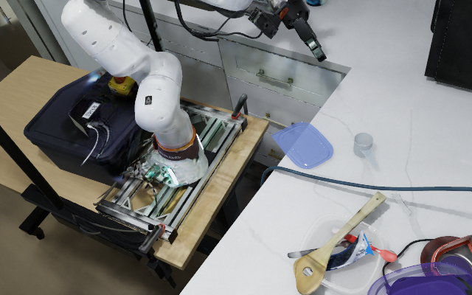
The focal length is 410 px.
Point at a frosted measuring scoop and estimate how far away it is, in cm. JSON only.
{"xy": [360, 150], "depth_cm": 105.5}
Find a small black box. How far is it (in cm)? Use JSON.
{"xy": [94, 108], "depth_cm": 125.9}
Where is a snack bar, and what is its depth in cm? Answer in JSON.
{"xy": [335, 259], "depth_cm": 89.0}
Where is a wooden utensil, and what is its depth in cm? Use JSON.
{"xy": [307, 285], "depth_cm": 83.0}
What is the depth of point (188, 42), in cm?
176.7
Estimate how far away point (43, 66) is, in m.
1.873
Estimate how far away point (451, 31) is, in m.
1.059
